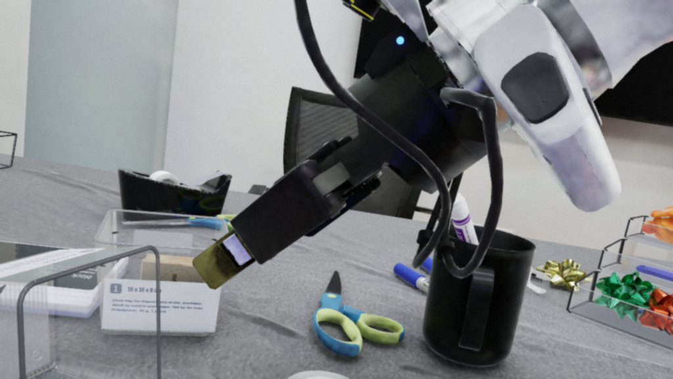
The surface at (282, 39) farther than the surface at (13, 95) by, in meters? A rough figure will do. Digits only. 1.0
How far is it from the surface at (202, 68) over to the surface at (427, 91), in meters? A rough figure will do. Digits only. 2.1
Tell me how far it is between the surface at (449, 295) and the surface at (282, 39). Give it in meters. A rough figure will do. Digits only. 1.9
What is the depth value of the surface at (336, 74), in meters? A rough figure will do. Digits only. 2.2
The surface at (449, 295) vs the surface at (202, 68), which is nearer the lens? surface at (449, 295)
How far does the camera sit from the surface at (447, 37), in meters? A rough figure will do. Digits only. 0.3
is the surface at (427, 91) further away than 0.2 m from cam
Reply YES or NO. YES
